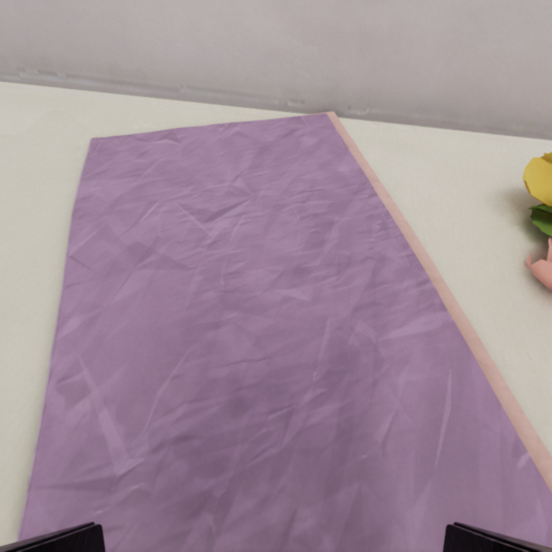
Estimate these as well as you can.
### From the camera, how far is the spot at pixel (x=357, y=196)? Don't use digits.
two hundred sixty millimetres

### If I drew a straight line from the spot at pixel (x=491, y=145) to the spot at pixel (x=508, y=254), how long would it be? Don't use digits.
one hundred fifty-three millimetres

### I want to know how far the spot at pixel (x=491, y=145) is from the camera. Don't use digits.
three hundred sixteen millimetres

